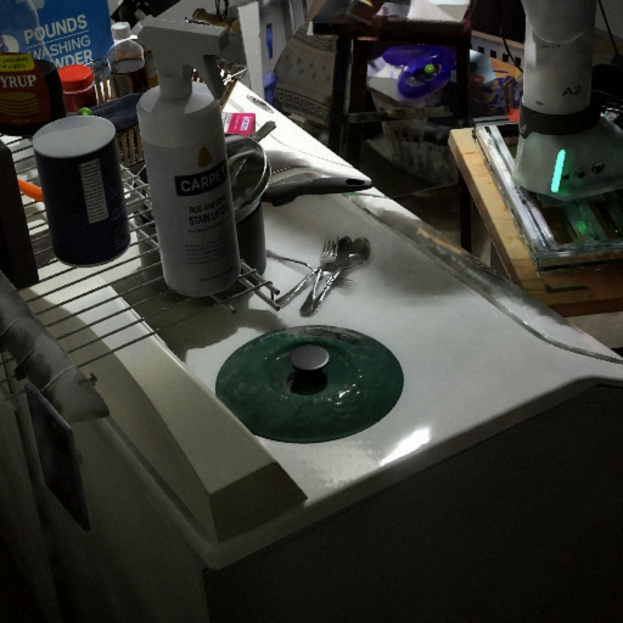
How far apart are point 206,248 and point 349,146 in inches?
96.23

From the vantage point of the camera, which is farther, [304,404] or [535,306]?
[535,306]

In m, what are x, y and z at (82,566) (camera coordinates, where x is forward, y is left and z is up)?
(2.087, 0.367, -0.408)

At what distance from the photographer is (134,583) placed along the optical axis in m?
1.787

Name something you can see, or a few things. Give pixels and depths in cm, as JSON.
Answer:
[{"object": "spoon", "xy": [357, 259], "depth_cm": 191.2}, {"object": "stool", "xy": [351, 29], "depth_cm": 317.3}, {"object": "white spray bottle", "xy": [177, 133], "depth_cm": 120.6}, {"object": "dark blue canister", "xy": [93, 219], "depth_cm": 133.4}, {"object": "dark green round lid", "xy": [347, 396], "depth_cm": 162.9}]

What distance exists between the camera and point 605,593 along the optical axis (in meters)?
1.973

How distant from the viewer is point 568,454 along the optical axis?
5.705ft

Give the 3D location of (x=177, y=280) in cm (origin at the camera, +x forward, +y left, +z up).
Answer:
(131.0, 13.5, 3.1)

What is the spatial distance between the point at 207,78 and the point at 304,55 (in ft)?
9.267

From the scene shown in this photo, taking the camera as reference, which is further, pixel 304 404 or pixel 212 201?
pixel 304 404

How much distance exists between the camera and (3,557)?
2726mm

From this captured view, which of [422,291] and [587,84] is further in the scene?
[587,84]

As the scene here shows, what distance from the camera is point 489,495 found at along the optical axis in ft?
5.527

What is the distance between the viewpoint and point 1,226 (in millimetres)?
911

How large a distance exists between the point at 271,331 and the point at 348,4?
167.0 cm

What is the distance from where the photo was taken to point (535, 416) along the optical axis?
1.654 m

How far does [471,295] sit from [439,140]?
6.235 ft

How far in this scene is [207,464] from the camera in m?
1.427
